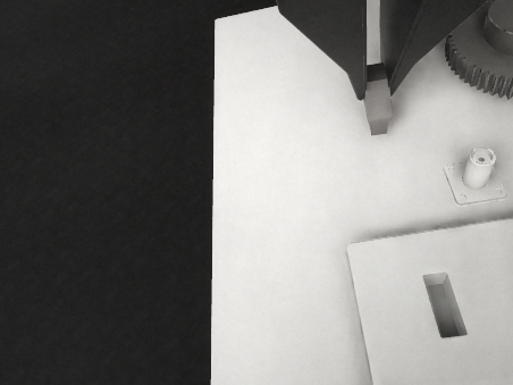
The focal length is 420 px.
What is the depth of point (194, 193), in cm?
18.8
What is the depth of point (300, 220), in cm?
16.3
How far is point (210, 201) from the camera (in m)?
0.184
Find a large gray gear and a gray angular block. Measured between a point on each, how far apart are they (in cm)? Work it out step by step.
Large gray gear: at (486, 40), depth ≈ 18.4 cm
Gray angular block: at (375, 102), depth ≈ 16.5 cm
Difference across the image ≈ 6.1 cm
Depth difference = 18.4 − 16.5 = 1.9 cm
Distance = √(difference across the image² + depth difference²) = √(6.1² + 1.9²) = 6.4 cm
